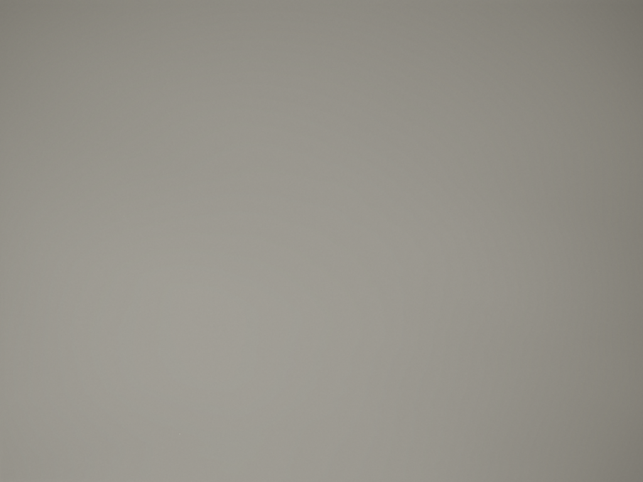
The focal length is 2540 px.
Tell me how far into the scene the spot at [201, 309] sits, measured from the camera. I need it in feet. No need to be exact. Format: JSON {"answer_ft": 14}
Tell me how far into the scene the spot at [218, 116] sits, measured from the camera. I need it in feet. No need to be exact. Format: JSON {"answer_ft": 13}
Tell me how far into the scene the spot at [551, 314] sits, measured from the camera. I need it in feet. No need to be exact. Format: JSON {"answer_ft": 12}
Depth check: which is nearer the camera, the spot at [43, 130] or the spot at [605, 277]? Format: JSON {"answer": "spot at [605, 277]"}
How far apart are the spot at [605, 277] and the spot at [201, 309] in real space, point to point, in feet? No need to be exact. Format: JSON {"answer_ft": 3}
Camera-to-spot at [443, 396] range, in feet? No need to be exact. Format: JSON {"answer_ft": 13}
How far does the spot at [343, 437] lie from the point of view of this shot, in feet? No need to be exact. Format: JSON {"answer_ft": 14}
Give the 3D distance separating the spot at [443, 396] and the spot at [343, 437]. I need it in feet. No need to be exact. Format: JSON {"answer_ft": 1}
